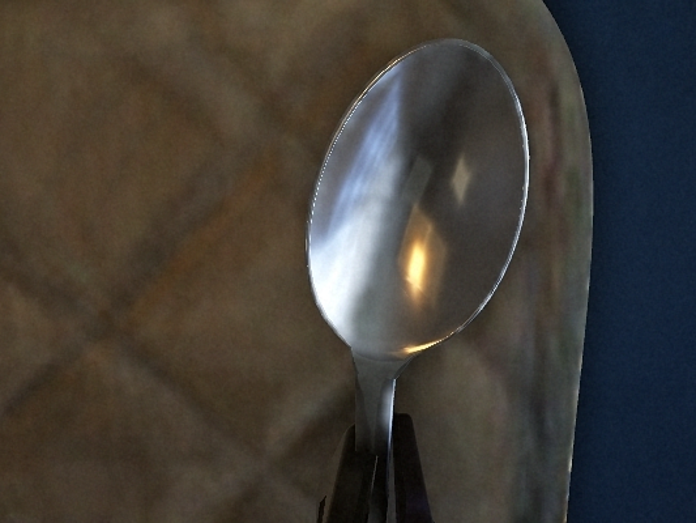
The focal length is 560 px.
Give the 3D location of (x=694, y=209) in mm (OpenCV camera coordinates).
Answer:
(75, -11, 125)

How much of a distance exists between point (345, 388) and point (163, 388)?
0.041 meters

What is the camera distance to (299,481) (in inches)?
5.34

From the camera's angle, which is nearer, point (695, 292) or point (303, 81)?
point (303, 81)

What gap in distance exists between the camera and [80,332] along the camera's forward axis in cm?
12.0

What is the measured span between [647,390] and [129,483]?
0.128 m

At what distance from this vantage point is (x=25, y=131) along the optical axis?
0.342 ft

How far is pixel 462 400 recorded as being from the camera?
0.420 ft

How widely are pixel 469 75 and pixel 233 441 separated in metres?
0.096

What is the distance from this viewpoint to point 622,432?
0.473ft

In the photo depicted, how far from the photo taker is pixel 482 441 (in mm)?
132

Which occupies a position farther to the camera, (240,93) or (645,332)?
(645,332)

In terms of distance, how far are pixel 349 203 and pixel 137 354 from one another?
0.064 metres

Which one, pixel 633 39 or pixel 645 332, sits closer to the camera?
pixel 633 39

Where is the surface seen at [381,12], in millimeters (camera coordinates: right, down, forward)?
(6, -46, 103)

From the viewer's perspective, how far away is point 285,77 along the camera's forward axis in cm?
10.4

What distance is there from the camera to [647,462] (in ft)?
0.484
